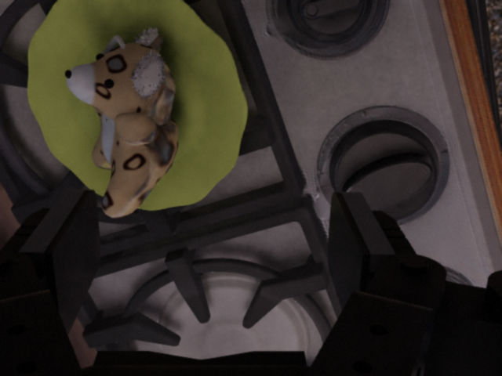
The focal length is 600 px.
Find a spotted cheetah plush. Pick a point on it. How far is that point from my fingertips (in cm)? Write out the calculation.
Where the fingertips would meet: pixel (214, 227), depth ≈ 15.5 cm
Spotted cheetah plush: pixel (133, 92), depth ≈ 20.8 cm
Forward = object depth − fingertip depth = 20.8 − 15.5 = 5.3 cm
Right of the fingertips ≈ -3.1 cm
Down from the fingertips ≈ -4.3 cm
Distance = √(forward² + right² + down²) = √(5.3² + (-3.1)² + (-4.3)²) = 7.5 cm
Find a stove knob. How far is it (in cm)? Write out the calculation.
Pixel: (391, 175)
Edges: (339, 142), (434, 189)
Apparent size = √((434 − 339)² + (189 − 142)²) = 106 px
Actual size ≈ 4.6 cm
Distance = focal length × actual size / apparent size = 600 × 4.6 / 106 = 26.0 cm
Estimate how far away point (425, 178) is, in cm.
25.1
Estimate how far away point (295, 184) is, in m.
0.272
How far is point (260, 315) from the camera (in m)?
0.291
